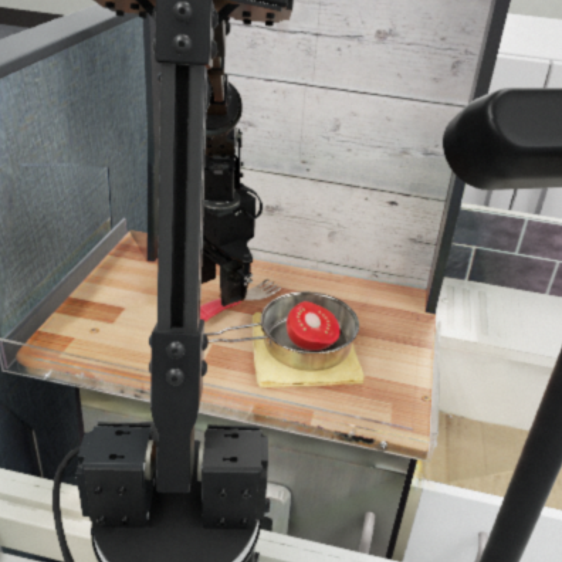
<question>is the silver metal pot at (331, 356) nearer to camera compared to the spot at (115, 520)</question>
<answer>Nope.</answer>
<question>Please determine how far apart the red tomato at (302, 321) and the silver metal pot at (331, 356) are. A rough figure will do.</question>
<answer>5 cm.</answer>
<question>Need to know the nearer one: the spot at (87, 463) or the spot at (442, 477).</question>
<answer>The spot at (87, 463).</answer>
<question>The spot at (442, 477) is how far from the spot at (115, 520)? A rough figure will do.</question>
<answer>43 cm.</answer>
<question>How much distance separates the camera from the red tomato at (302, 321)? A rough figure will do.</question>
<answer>64 cm.</answer>
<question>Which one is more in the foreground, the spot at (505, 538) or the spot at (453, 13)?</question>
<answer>The spot at (505, 538).</answer>
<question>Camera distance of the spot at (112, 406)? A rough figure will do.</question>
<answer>65 cm.</answer>
